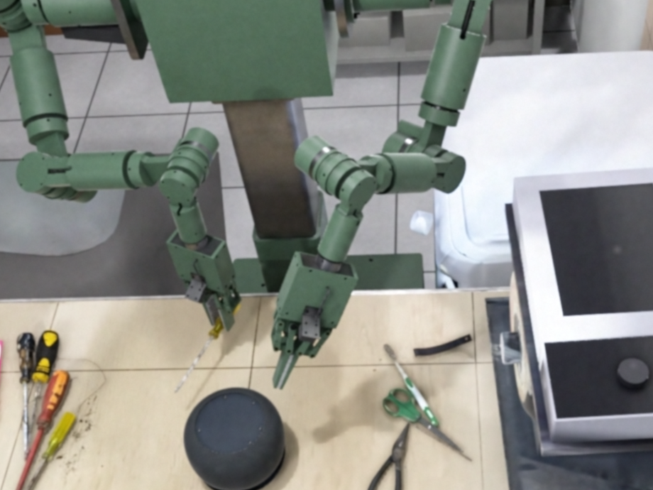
(1) what depth is the yellow-handled screwdriver near (67,417) at
[1] 2.34 m
[2] 3.30 m
[3] 1.66 m
Solution: [3]
(2) what depth is the green-handled scissors near (407,407) at
[1] 1.61 m
[2] 0.71 m
[3] 2.42 m
[4] 1.07 m
Solution: [1]
(3) what depth is the spot at (428,126) at
[1] 1.02 m
[2] 1.53 m
Solution: [2]
(4) what depth is the spot at (209,170) at
[1] 3.38 m
[2] 1.62 m
[3] 7.03 m
Solution: [1]
(5) what depth is the spot at (415,133) at
[1] 0.36 m
[2] 1.57 m
[3] 0.96 m
[4] 0.59 m
Solution: [2]
